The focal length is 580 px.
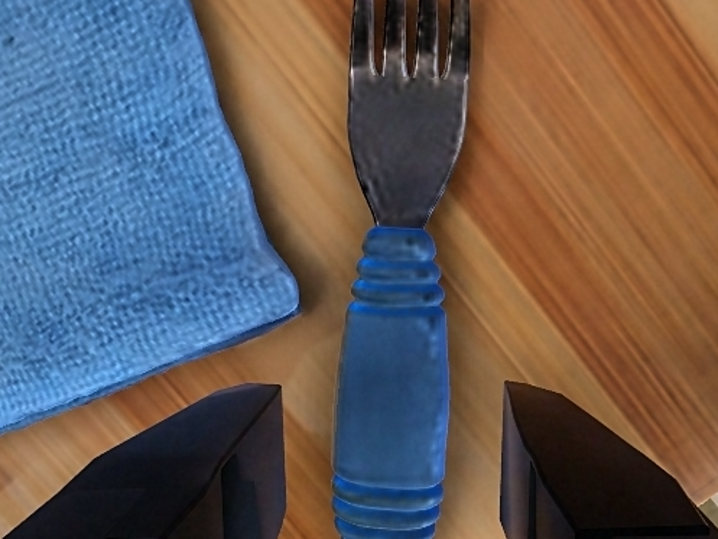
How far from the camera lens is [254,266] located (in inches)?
4.91

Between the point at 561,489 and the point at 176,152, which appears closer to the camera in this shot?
the point at 561,489

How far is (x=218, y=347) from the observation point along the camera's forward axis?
0.440 feet

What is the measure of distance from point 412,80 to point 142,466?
8.8 centimetres

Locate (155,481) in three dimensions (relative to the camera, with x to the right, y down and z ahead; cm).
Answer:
(-2.2, 2.3, 6.9)

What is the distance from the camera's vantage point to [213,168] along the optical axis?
0.13 metres

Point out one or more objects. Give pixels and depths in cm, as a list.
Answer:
- fork (403,113): 12.2 cm

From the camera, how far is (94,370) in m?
0.13

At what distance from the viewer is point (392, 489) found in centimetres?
12.5

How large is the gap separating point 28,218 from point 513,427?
0.11 metres

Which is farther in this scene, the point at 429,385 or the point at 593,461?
the point at 429,385

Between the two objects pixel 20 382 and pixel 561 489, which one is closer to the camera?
pixel 561 489

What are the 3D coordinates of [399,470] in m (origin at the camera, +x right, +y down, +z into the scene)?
(0.009, 0.042, 0.122)

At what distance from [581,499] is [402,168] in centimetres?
7.8

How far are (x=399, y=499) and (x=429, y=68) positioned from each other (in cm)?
9.1

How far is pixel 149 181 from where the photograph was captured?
0.421ft

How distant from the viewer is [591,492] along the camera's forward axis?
0.202 feet

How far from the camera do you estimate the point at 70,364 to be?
0.13 metres
